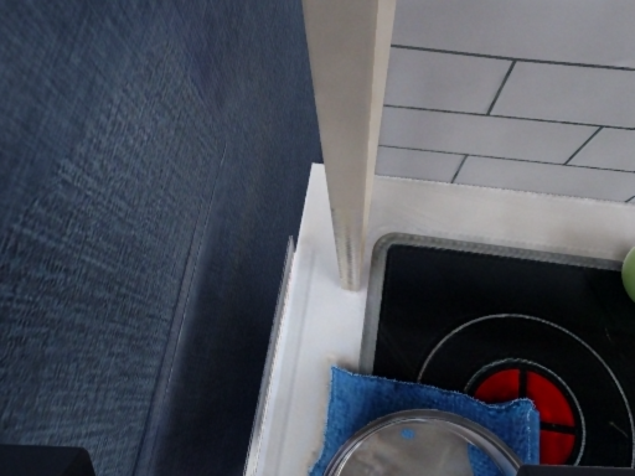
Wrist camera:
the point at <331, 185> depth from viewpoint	4.9 in
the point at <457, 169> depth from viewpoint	10.2 in
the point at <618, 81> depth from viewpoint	6.9 in
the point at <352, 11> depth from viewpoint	2.6 in
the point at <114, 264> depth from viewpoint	9.2 in
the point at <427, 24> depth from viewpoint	6.4 in
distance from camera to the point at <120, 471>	10.6 in
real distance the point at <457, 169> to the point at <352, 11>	8.2 in
